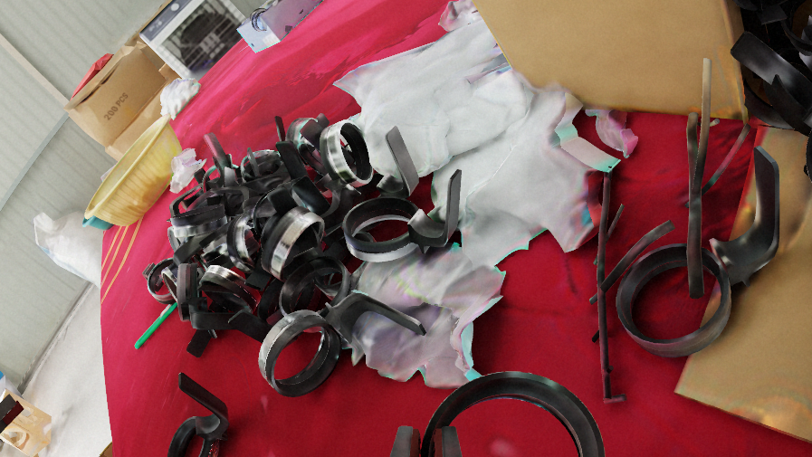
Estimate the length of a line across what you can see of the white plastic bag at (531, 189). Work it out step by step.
True size: about 13.5 cm
Opposite edges: (461, 243), (591, 144)
Size in the image = sqrt((591 - 461)^2 + (243 - 144)^2) = 163 px
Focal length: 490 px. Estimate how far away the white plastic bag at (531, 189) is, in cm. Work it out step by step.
Distance = focal length * true size / size in the image = 490 * 13.5 / 163 = 40.6 cm
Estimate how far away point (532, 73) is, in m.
0.43
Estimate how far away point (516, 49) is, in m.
0.42
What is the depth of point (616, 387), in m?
0.28
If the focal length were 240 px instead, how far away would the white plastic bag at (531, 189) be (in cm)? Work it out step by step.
Distance = focal length * true size / size in the image = 240 * 13.5 / 163 = 19.9 cm
